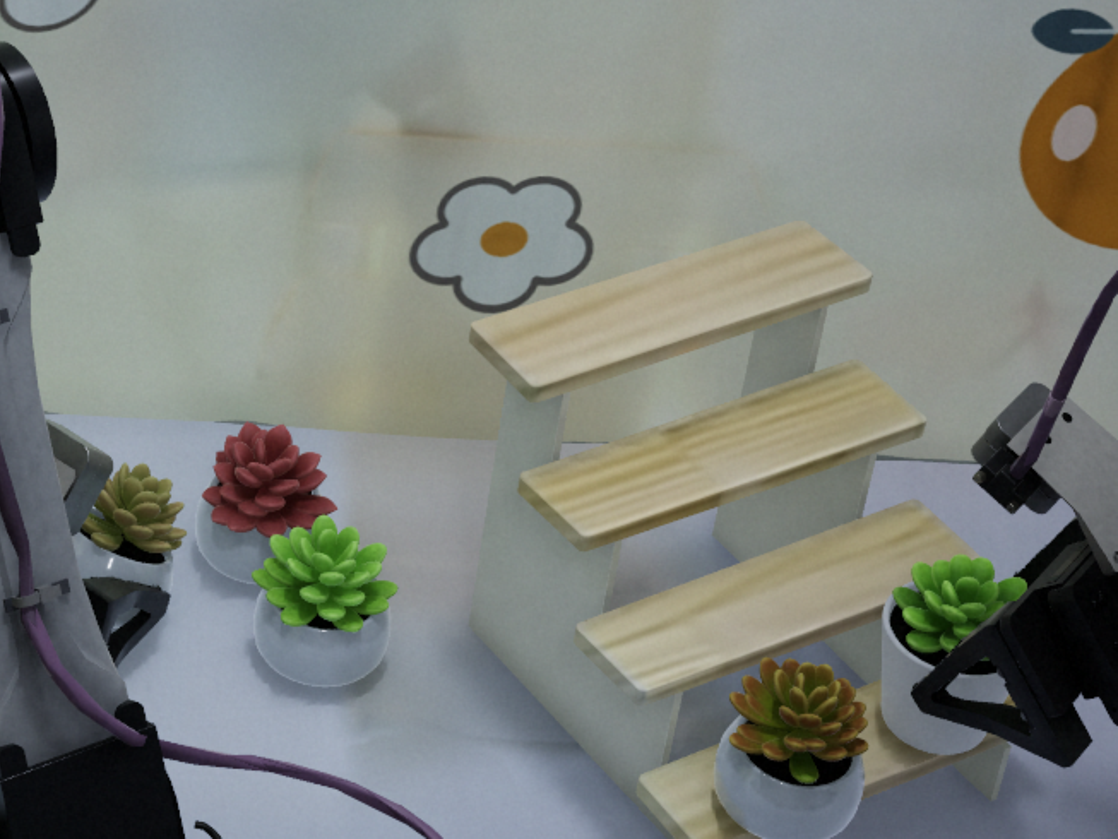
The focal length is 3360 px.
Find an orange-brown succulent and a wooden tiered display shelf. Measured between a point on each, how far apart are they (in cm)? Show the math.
Orange-brown succulent: at (810, 749), depth ≈ 141.1 cm
Wooden tiered display shelf: at (781, 428), depth ≈ 153.7 cm
Difference in the image plane ≈ 12.6 cm
Depth difference = 153.7 − 141.1 = 12.6 cm
Total distance = √(difference in the image plane² + depth difference²) = √(12.6² + 12.6²) = 17.8 cm
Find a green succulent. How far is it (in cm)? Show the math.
Pixel: (310, 639)
Edges: (325, 515), (325, 686)
Apparent span = 686 − 515 = 171 px
Real span ≈ 7.9 cm
Distance from the camera = focal length × real span / apparent span = 3360 × 7.9 / 171 = 155.2 cm
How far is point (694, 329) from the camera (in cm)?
151.2
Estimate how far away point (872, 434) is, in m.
1.539
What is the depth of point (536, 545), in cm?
153.8
